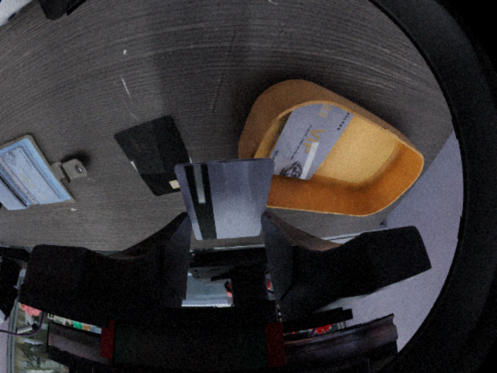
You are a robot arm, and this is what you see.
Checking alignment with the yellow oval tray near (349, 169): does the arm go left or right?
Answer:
right
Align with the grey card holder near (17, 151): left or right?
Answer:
left
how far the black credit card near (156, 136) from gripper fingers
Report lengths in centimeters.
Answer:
8.1
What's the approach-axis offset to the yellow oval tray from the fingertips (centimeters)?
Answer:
6.0
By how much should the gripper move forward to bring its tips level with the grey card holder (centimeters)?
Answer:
4.1
